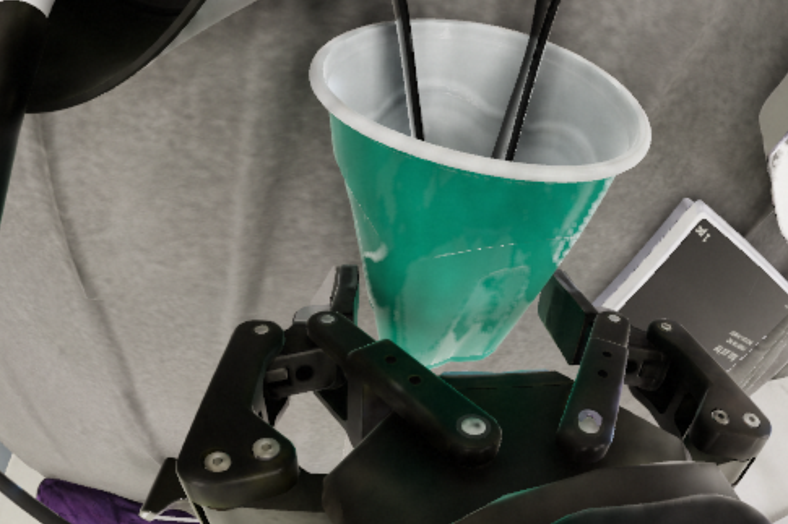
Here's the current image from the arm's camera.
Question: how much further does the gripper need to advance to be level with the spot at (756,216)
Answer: Approximately 1.0 inches

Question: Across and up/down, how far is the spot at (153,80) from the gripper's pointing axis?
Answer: Left by 4.8 inches / up by 3.4 inches

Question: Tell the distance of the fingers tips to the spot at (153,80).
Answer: Approximately 5.9 inches

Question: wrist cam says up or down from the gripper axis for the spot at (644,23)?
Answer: Up

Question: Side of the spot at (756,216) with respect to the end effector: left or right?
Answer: Right

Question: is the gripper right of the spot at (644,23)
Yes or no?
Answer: No

